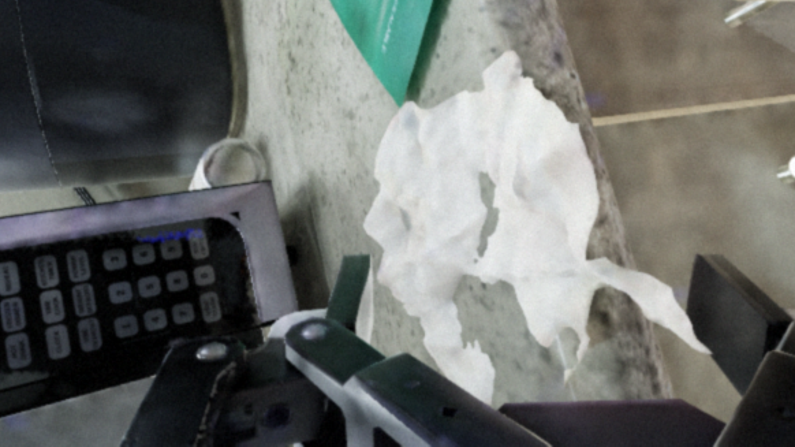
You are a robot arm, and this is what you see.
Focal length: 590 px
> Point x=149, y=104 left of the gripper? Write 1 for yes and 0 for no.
1
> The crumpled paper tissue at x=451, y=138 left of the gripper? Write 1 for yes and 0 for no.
1
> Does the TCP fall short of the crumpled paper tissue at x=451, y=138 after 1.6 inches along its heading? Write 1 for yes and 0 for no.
1
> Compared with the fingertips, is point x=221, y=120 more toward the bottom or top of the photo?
top
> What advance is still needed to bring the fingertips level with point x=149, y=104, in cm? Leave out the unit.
32.0
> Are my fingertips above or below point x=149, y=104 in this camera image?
below
